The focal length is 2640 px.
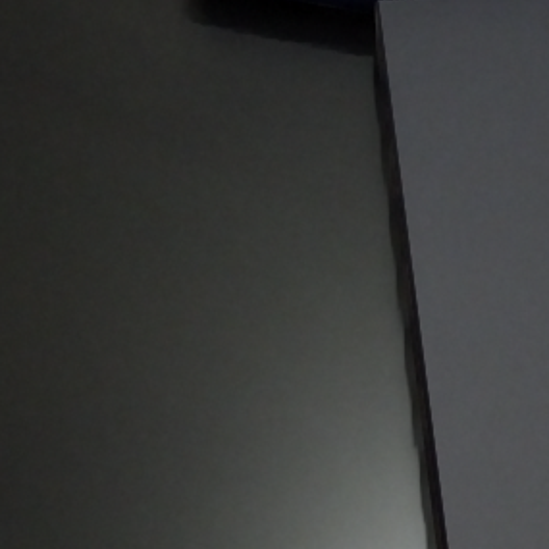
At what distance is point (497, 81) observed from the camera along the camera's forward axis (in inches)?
22.25

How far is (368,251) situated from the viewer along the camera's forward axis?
53.4cm

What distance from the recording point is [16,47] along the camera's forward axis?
2.024 ft

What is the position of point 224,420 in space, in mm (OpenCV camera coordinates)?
(-9, 27, 487)

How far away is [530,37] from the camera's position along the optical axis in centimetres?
58.2

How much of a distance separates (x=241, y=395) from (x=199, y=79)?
0.13 m

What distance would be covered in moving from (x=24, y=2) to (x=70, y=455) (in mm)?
187

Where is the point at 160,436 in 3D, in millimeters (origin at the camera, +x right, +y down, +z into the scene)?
(-21, 30, 483)

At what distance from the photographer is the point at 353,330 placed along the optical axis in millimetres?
510

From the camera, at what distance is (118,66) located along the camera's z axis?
1.990 feet

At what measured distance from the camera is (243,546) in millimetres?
455

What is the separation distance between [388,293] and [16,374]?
75mm

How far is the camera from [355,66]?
60.2cm

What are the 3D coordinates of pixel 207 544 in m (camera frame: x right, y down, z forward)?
(-0.012, 0.046, 0.456)

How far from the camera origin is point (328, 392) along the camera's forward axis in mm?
493
